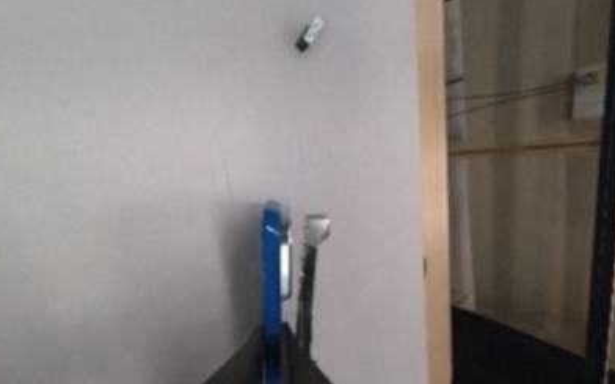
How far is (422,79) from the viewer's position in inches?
13.37

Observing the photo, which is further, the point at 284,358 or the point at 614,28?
the point at 614,28

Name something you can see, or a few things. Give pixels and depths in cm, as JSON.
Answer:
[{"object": "blue stapler", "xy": [273, 287], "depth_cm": 13.0}]

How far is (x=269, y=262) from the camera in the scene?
12.7 cm

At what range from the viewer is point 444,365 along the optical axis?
423 mm

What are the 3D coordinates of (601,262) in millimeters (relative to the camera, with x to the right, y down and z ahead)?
(787, 198, 748)

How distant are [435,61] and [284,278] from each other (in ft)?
1.20

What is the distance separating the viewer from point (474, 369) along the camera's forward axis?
1.04 m

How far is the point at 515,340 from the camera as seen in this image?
1038 millimetres

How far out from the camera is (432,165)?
0.36m

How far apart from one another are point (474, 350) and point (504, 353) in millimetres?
99

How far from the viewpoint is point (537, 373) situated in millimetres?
978

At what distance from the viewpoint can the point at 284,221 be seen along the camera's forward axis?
0.14 m

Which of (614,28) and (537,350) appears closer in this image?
(614,28)

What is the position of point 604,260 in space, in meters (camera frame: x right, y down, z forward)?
(0.789, 0.192, 0.743)

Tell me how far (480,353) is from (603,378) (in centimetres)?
36.0

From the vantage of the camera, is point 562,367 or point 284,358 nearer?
point 284,358
